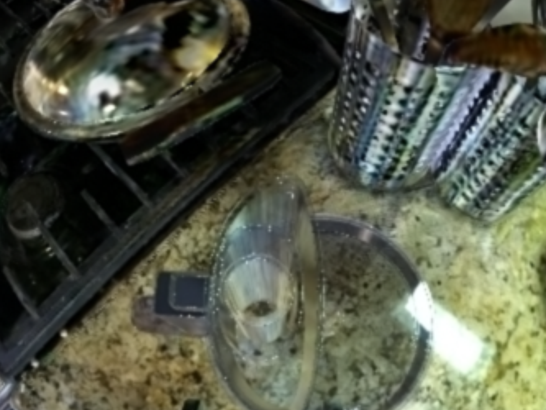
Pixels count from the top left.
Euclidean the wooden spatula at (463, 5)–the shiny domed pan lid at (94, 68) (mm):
311
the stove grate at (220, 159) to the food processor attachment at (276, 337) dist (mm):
229
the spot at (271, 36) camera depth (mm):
474
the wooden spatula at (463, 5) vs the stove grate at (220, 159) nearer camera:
wooden spatula
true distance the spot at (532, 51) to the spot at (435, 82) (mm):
74
